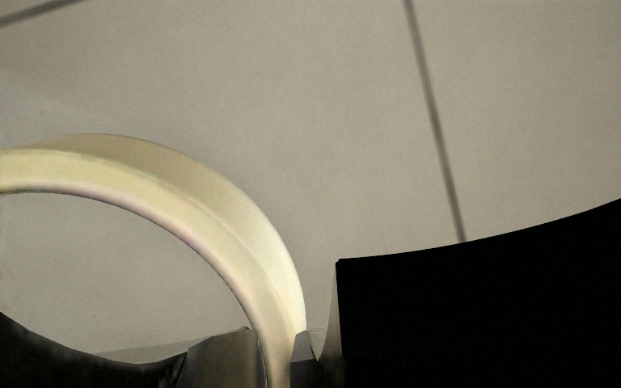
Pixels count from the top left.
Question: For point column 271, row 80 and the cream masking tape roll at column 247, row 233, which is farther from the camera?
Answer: point column 271, row 80

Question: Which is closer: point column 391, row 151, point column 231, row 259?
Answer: point column 231, row 259

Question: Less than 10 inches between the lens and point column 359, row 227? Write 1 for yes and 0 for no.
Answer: 1

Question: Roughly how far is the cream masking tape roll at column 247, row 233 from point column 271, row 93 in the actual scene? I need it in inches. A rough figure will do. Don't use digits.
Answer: three inches

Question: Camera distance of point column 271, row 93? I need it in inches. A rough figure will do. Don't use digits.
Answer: six inches

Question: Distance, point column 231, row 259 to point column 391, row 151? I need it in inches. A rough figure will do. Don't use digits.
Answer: three inches

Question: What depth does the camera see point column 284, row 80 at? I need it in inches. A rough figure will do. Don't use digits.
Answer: six inches

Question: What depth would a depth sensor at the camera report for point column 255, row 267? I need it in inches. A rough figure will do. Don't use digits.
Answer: three inches

